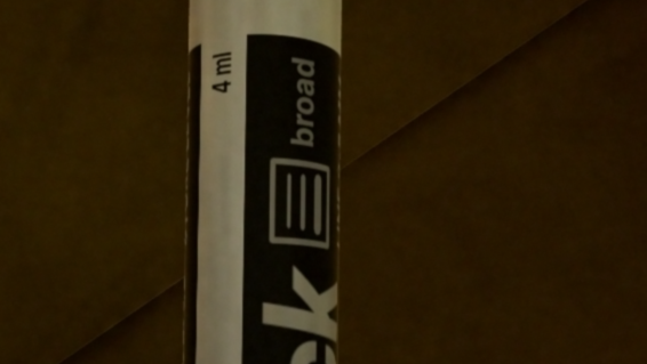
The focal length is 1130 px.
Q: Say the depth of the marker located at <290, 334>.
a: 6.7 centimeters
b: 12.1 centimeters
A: b
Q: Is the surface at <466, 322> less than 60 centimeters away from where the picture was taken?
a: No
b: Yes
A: b
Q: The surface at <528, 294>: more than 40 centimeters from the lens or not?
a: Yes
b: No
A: b
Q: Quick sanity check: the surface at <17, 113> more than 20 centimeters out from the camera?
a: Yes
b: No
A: a
